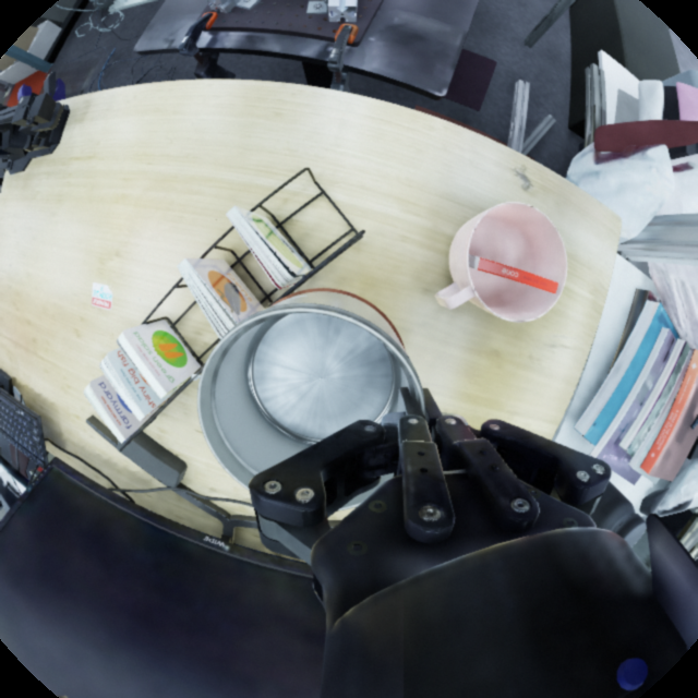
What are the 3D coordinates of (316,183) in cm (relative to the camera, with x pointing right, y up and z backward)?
(-3.9, 19.8, -33.8)

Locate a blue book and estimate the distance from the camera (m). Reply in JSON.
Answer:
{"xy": [627, 373], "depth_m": 0.376}

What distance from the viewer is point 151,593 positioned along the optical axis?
0.28m

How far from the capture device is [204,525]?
1.575ft

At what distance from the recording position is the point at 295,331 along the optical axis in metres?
0.20

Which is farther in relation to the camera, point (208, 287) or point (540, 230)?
point (540, 230)

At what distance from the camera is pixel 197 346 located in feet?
1.29

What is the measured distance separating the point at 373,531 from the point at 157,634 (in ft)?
1.45

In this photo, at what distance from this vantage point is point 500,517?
0.07 meters

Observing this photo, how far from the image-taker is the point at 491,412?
1.358 feet

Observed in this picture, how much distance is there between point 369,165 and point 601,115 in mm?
748

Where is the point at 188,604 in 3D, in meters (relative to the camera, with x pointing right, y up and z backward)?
(-0.221, -0.352, -0.287)

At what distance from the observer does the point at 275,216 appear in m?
0.35

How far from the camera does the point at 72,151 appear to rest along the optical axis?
308 millimetres

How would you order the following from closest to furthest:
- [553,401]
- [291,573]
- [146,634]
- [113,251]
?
[146,634] < [113,251] < [291,573] < [553,401]

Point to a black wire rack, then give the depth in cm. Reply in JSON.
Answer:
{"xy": [308, 275], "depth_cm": 26.3}

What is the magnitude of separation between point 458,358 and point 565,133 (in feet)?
4.48

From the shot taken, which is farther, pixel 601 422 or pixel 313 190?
pixel 601 422

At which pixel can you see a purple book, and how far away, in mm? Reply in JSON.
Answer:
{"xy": [650, 370], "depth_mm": 354}

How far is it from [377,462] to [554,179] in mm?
448
